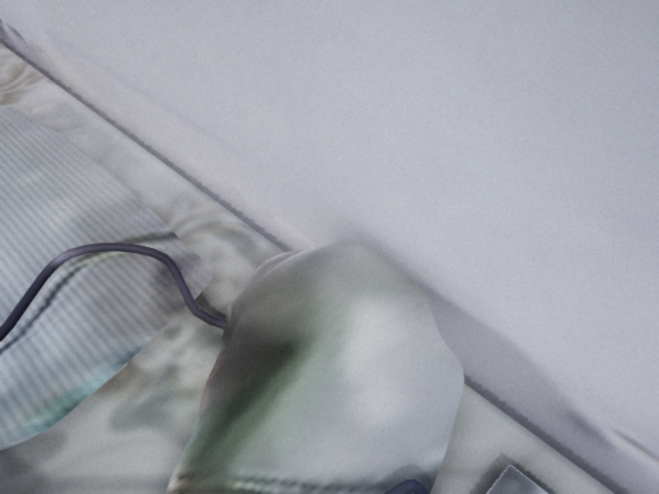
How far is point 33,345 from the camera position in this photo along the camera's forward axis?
0.195m

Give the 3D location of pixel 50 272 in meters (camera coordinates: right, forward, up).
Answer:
(-0.127, 0.216, -0.012)

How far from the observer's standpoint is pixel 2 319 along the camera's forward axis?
0.207 meters

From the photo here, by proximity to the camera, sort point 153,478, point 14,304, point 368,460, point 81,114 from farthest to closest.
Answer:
point 81,114 > point 14,304 > point 153,478 > point 368,460

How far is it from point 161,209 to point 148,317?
3.18 inches

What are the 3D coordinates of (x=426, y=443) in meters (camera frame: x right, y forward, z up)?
(0.032, 0.154, -0.064)

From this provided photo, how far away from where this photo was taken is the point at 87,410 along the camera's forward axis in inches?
7.43

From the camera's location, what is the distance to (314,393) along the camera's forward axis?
0.167 meters

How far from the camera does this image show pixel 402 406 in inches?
6.24

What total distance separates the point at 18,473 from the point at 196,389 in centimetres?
6.8

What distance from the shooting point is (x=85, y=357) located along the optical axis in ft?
0.621

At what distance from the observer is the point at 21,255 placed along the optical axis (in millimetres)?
229

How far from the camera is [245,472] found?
6.07 inches

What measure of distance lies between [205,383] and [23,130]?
219 mm

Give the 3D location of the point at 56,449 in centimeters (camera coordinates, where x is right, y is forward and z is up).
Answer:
(-10.4, 17.9, -7.7)

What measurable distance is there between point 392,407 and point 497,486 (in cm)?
4.2

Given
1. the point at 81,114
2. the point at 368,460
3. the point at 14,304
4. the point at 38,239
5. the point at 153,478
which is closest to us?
the point at 368,460

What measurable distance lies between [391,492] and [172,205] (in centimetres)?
19.0

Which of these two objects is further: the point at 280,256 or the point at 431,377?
the point at 280,256

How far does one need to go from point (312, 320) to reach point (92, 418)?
95mm

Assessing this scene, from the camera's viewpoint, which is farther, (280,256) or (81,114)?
(81,114)

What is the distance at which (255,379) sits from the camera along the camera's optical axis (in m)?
0.183

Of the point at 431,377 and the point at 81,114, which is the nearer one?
the point at 431,377
